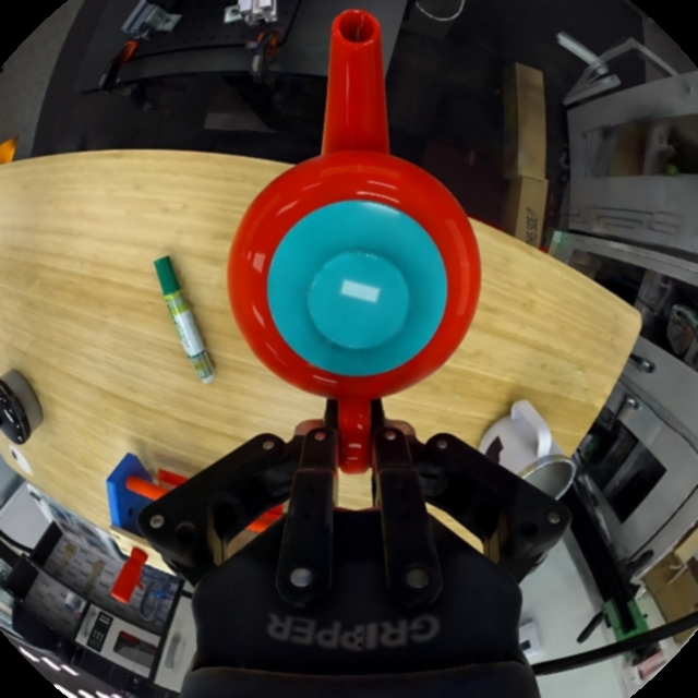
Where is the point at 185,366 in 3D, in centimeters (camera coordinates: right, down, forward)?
(-17.6, 1.9, 30.2)

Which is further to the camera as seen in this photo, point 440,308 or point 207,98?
point 207,98

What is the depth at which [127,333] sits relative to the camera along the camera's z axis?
0.287 m

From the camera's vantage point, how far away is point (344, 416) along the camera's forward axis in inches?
4.57

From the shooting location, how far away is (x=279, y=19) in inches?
9.92

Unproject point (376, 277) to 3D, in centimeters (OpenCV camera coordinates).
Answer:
(0.7, -1.8, 7.8)

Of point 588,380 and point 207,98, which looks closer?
point 588,380

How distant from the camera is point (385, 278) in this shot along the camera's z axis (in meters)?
0.079

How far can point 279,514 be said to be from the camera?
38.0 centimetres

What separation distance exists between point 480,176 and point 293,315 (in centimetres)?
121.7

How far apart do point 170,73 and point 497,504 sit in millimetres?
617

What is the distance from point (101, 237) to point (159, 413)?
0.725ft

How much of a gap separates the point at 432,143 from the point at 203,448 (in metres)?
1.174

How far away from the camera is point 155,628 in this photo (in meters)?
0.553

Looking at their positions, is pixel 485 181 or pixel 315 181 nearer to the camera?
pixel 315 181

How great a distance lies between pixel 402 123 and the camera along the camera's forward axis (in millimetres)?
910

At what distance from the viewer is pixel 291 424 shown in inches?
12.91
